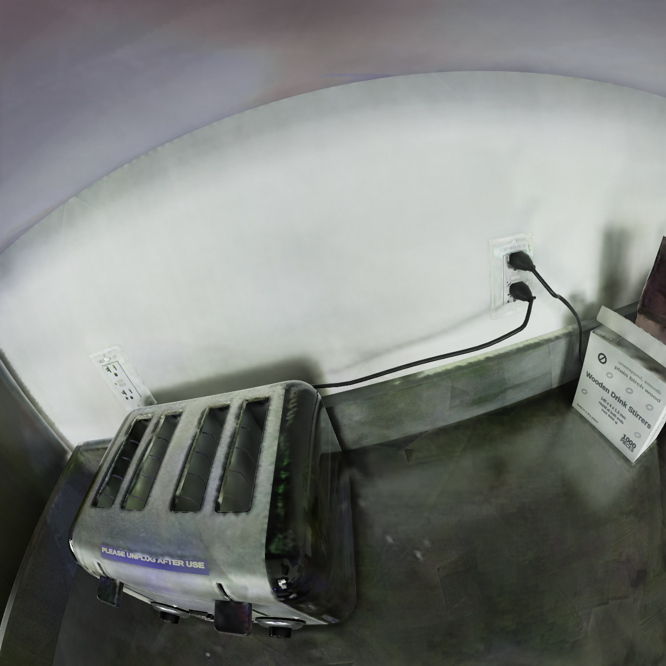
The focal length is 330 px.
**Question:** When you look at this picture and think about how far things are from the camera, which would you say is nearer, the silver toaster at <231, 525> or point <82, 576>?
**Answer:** silver toaster at <231, 525>

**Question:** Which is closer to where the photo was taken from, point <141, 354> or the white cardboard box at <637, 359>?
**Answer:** white cardboard box at <637, 359>

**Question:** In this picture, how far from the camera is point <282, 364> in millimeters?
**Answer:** 413

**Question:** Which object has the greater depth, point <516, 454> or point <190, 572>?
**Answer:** point <516, 454>

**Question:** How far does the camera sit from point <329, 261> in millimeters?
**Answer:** 348

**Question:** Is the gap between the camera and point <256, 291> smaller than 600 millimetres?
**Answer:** Yes

